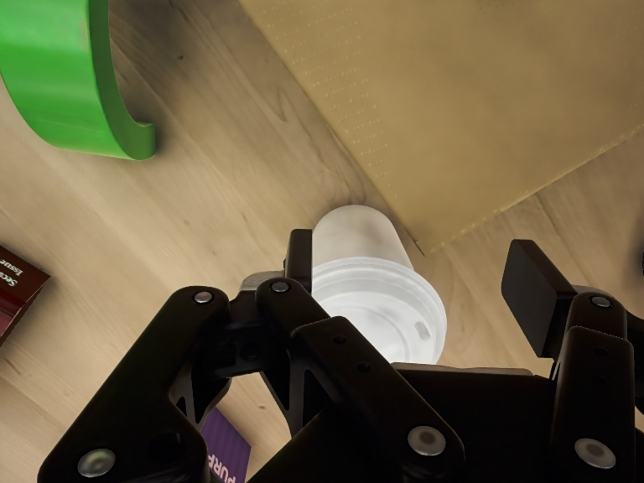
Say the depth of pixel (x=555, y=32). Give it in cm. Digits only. 16.8
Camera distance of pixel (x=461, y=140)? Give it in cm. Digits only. 18.7
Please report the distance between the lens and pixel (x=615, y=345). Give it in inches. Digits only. 3.8
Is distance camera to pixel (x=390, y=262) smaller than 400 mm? yes
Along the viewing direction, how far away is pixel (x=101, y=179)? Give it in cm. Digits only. 29.3
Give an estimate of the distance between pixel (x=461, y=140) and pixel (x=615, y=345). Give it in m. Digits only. 0.109
